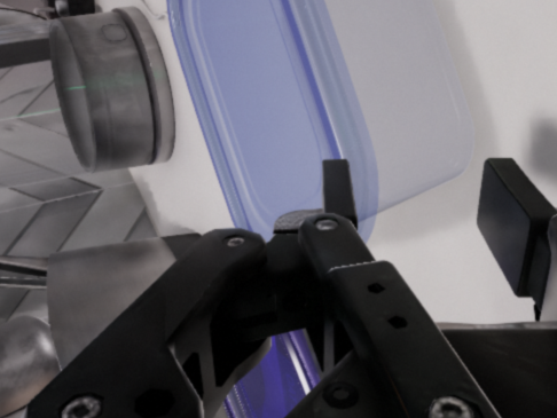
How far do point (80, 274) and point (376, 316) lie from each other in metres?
0.454

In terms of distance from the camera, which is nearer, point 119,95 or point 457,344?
point 457,344

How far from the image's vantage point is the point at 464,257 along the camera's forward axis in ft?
0.858

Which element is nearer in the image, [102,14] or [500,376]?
[500,376]

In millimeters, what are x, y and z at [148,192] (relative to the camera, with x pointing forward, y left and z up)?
(709, 155, 19)

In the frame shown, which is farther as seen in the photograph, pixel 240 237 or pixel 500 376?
pixel 240 237

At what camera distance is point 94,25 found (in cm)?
53.7

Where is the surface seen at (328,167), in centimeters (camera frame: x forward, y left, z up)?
(15.6, -1.3, 1.1)

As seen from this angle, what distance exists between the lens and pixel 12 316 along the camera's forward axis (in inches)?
23.94

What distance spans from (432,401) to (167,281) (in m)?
0.052

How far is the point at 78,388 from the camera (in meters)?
0.083

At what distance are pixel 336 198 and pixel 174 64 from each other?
1.366ft

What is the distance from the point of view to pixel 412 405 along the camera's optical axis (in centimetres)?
7.3

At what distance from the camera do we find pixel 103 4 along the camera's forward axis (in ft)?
2.218

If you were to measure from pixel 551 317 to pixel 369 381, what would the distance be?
4.6 centimetres

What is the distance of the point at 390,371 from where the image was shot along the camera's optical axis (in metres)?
0.078

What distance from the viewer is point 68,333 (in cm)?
46.9

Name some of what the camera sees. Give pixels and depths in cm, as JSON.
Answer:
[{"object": "glass electric kettle", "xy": [57, 92], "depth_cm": 50.5}]
